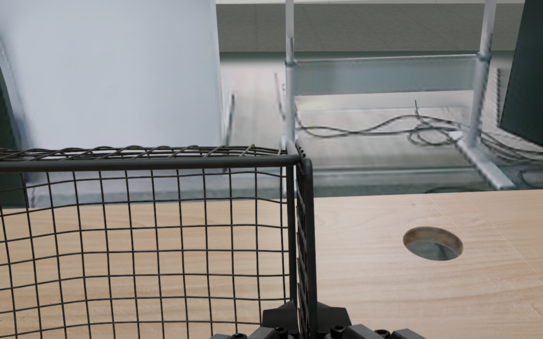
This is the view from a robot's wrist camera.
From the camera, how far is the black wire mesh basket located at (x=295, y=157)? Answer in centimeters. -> 16 centimeters
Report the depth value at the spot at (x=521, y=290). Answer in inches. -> 14 inches
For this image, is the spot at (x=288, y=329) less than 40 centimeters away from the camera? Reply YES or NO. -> YES
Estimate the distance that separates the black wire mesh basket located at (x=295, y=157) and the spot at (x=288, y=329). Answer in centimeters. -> 6 centimeters
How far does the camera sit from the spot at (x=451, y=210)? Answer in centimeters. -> 46 centimeters
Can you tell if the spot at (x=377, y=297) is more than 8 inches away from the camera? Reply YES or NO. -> YES
